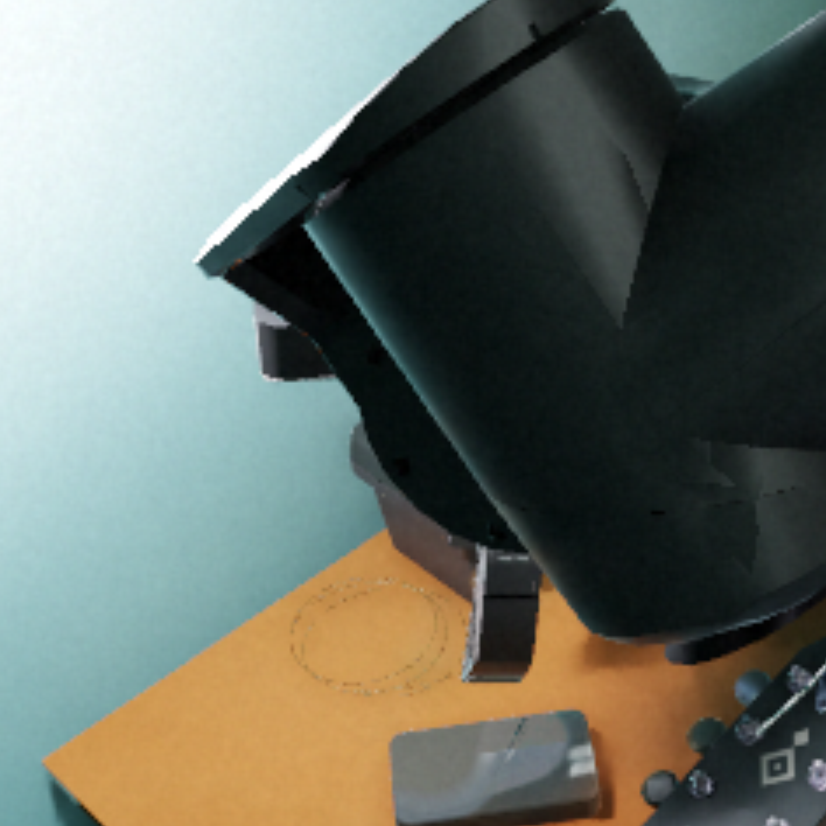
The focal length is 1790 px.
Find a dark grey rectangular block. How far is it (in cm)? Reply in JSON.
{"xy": [544, 747], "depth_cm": 92.7}
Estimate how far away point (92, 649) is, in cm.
95.9
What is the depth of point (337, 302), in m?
0.432
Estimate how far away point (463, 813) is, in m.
0.897
